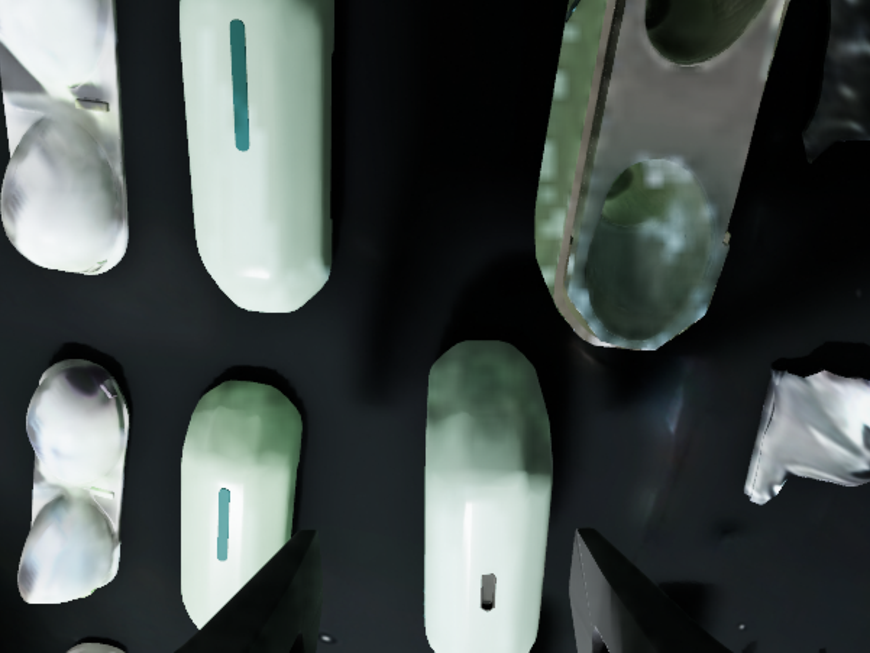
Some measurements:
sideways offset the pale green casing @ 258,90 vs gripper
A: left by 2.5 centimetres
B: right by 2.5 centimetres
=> A
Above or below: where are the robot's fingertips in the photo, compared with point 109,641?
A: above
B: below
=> A
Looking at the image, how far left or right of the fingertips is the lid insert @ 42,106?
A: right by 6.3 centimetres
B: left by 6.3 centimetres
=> B
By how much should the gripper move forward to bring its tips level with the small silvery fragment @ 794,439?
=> 2.0 centimetres
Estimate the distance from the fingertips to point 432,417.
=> 2.4 centimetres
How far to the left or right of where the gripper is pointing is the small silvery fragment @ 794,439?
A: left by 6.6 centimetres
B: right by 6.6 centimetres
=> B
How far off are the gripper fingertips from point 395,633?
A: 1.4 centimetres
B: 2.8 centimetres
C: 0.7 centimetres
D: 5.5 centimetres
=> D
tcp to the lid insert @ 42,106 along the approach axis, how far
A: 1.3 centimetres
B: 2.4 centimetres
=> B
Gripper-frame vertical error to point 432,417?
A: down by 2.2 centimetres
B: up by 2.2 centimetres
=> B
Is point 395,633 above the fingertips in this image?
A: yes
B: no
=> B
